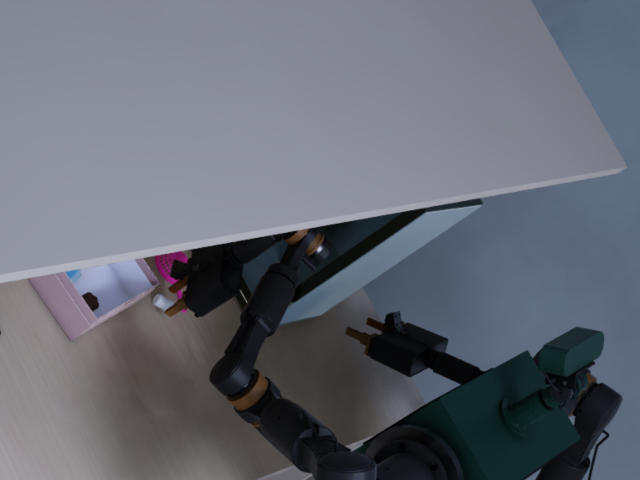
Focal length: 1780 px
How far into the scene is the spot at pixel [91, 317], counting from the camera, in meters? No need to be exact. About 2.9 m.
For the spot at pixel [300, 433] and the spot at pixel [431, 349], whose distance to the camera is larger? The spot at pixel [431, 349].
Let me check the distance from the spot at pixel [502, 422] to the spot at pixel [300, 433]. (in meters) No need to be exact. About 0.4 m.
Give me the direct distance from the spot at pixel [394, 434] to the spot at pixel [431, 349]. (in meters) No need to be exact. About 0.7 m.
Q: distance between the spot at pixel [91, 317] and the spot at pixel [393, 472], in meters? No need to be exact. About 0.6 m.
distance from camera to the spot at pixel [394, 434], in meters? No need to be exact. About 2.7 m.
